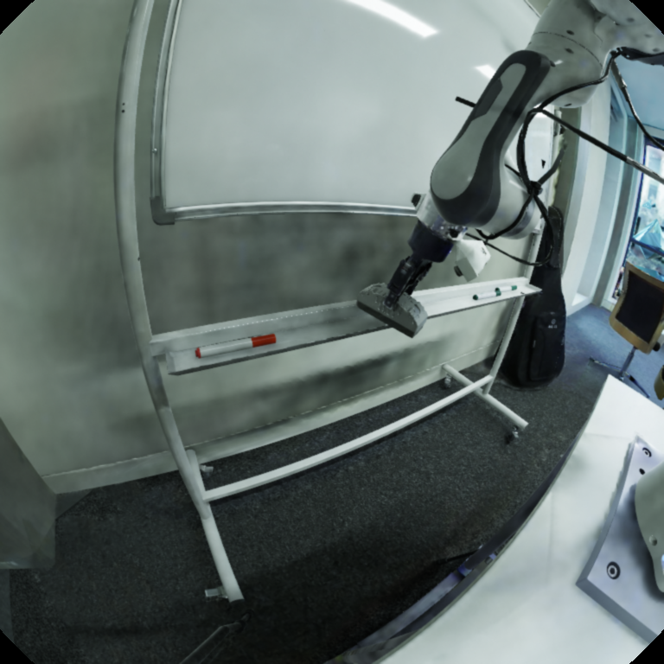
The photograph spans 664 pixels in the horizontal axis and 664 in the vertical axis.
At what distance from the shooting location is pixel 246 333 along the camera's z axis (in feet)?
1.720

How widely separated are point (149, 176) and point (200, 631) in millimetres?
1128

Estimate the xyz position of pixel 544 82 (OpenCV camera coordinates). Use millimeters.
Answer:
(237, -279, 202)

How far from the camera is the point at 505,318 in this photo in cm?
173.5

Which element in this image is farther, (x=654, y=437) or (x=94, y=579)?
(x=94, y=579)

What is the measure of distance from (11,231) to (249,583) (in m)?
1.078

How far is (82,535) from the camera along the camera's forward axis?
0.604m

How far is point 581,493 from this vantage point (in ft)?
0.679

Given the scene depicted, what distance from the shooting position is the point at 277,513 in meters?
0.860

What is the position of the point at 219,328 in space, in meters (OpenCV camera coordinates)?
(-0.190, -0.005, 0.494)

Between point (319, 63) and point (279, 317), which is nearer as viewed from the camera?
point (319, 63)

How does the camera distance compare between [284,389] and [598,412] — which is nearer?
[598,412]

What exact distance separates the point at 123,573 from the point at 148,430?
48.2 cm

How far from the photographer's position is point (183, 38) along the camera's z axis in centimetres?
24.6

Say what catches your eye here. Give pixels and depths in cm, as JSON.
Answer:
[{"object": "marker", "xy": [201, 351], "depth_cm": 44.9}]

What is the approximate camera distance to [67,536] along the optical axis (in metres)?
0.576

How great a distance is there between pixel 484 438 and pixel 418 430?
315 millimetres

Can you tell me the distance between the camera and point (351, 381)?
1203 mm
